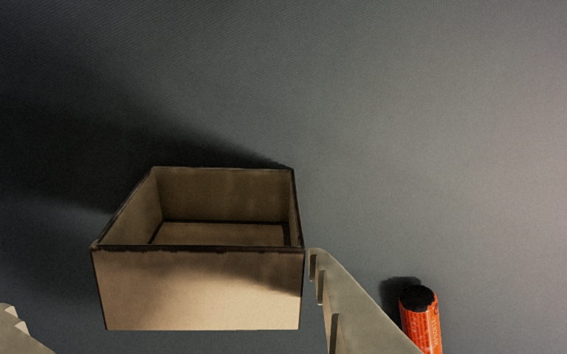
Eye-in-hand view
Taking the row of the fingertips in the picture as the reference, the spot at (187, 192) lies above it.
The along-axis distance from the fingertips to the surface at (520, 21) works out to 2 in.
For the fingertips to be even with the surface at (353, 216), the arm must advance 2 in.
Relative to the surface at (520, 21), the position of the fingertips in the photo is lower.
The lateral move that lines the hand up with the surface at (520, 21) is 4 in right.
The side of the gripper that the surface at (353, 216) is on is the right.
